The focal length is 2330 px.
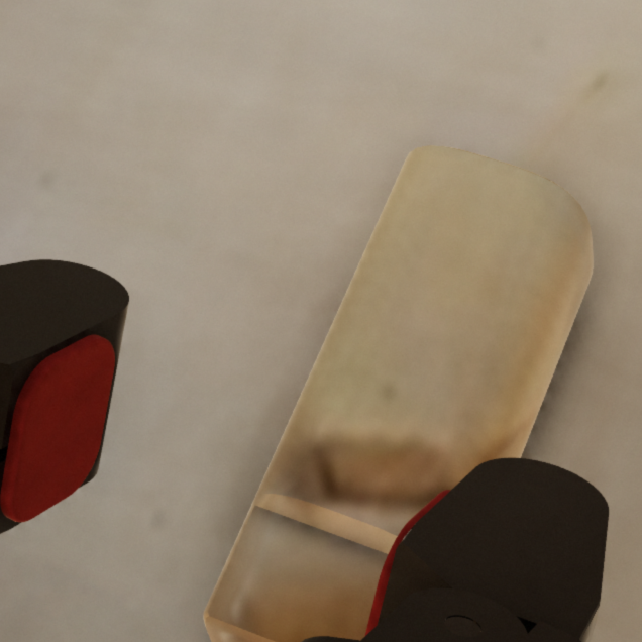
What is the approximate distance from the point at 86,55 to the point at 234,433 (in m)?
0.121

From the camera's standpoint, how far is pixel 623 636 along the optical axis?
502 mm

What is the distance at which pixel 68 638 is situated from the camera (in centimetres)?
51.9

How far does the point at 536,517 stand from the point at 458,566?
26 mm

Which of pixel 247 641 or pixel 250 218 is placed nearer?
pixel 247 641

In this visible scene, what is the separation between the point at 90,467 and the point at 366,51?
0.587 feet

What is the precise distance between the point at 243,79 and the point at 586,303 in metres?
0.110

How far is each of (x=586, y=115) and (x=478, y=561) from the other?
210 millimetres

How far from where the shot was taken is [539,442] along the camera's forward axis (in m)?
0.529

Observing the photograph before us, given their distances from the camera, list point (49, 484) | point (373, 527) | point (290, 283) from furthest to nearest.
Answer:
point (290, 283) → point (373, 527) → point (49, 484)

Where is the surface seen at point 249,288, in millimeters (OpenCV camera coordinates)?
(-17, -8, 560)

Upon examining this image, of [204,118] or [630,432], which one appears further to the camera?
[204,118]

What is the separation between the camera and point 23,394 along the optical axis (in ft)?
1.382

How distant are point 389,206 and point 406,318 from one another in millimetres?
33

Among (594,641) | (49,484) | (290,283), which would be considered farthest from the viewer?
(290,283)

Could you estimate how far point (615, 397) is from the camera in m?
0.532

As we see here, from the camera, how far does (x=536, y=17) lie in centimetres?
59.1

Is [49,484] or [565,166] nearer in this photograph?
[49,484]

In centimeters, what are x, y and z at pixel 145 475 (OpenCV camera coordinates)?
(-4.0, 3.6, 53.7)

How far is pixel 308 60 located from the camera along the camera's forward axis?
593 millimetres

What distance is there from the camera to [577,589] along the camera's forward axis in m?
0.386

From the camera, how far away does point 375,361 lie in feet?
1.609

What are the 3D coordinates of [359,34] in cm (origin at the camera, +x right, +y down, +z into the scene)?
(1.0, -7.3, 59.5)
